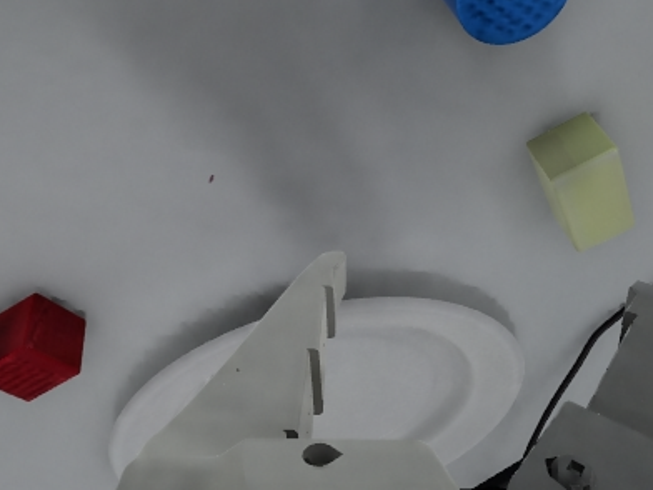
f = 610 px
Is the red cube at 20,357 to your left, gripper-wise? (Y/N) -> Y
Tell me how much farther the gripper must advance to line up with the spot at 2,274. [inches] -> about 0.9 in
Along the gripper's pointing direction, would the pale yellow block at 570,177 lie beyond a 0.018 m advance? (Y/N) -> Y
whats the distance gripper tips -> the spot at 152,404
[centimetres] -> about 12.1 cm
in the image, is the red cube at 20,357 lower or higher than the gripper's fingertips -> lower
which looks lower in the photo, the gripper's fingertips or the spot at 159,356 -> the spot at 159,356
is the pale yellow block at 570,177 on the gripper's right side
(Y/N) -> Y
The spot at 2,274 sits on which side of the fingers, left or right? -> left
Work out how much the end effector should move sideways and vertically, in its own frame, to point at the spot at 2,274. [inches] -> left 4.4 in, then down 0.8 in
